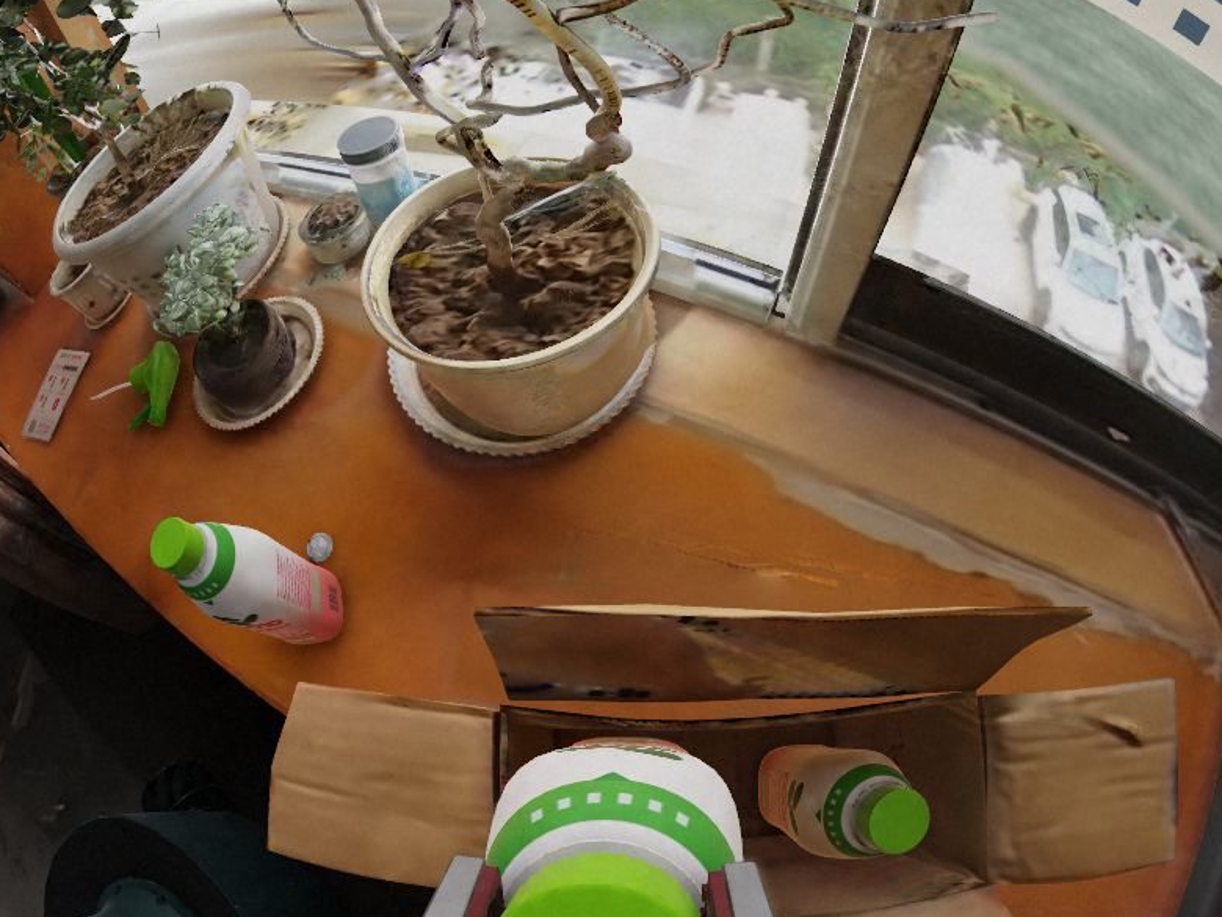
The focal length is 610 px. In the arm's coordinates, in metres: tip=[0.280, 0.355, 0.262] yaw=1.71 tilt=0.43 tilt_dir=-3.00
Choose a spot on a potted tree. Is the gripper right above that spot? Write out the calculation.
Potted tree: at (522, 295)
Where the gripper would land: (624, 790)
Gap right in the image ≈ -0.073 m
Gap up in the image ≈ 0.304 m
Image right, in the arm's axes = (cos(yaw), sin(yaw)) = (cos(1.71), sin(1.71)) = (-0.139, 0.990)
Image up, in the arm's axes = (-sin(yaw), cos(yaw)) = (-0.990, -0.139)
Move = gap right × image right + gap up × image up = -0.073 × (-0.139, 0.990) + 0.304 × (-0.990, -0.139) = (-0.291, -0.115) m
Target = tip + move = (0.280, 0.355) + (-0.291, -0.115) = (-0.011, 0.240) m
Distance to move = √((-0.291)² + (-0.115)²) = 0.313 m
Lined up (within 0.02 m)? 0.313 ≥ 0.02, so no
